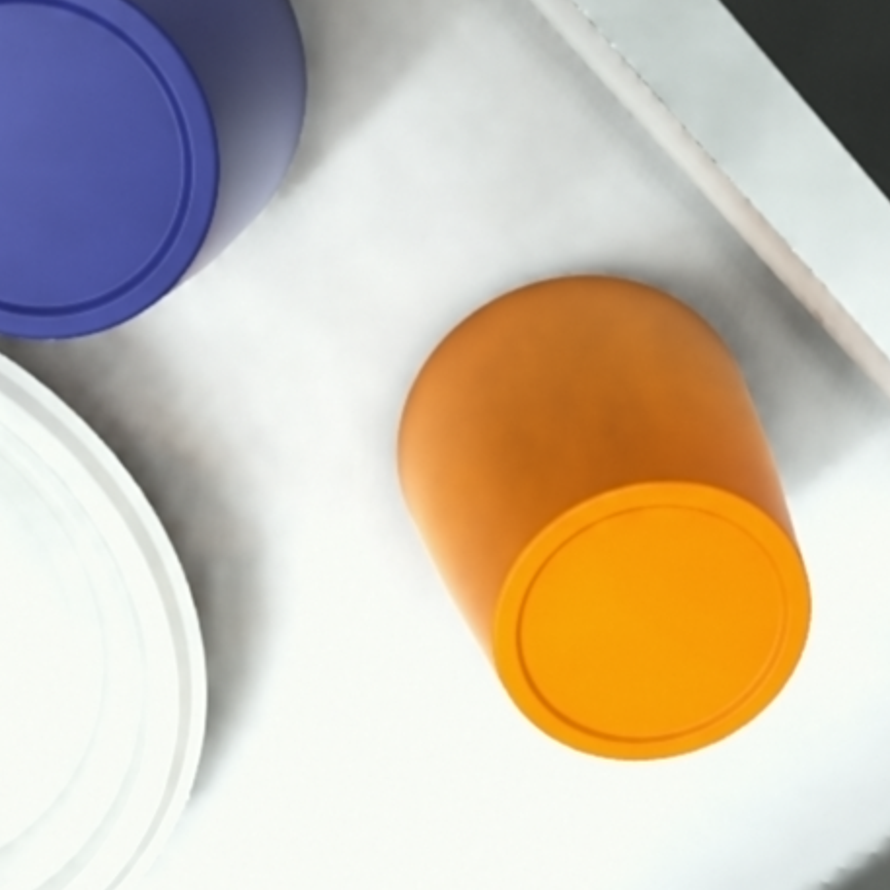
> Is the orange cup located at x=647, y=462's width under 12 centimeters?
yes
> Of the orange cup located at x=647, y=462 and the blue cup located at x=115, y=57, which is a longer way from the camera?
the orange cup
